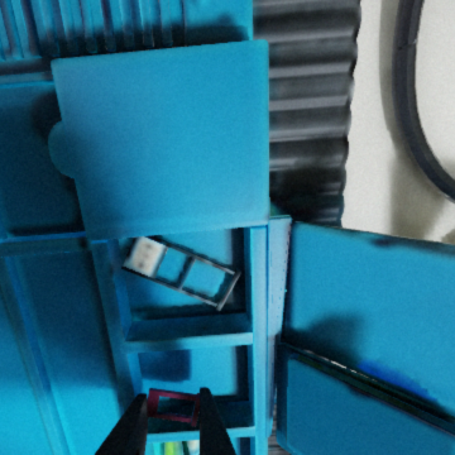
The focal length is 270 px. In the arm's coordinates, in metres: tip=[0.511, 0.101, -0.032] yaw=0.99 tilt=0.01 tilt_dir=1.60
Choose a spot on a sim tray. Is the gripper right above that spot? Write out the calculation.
Sim tray: pixel (156, 248)
Spot straight below the gripper: (175, 378)
Offset right in the picture ≈ -0.005 m
Offset up in the picture ≈ 0.057 m
Picture right, in the arm's axes = (cos(yaw), sin(yaw)) = (cos(0.99), sin(0.99)) = (0.549, 0.836)
Picture up, in the arm's axes = (-sin(yaw), cos(yaw)) = (-0.836, 0.549)
Move = offset right × picture right + offset up × picture up = -0.005 × (0.549, 0.836) + 0.057 × (-0.836, 0.549) = (-0.050, 0.027) m
Goal = tip + move = (0.511, 0.101) + (-0.050, 0.027) = (0.461, 0.128) m
Distance to move = √((-0.050)² + 0.027²) = 0.057 m
Lined up (within 0.02 m)? 0.057 ≥ 0.02, so no
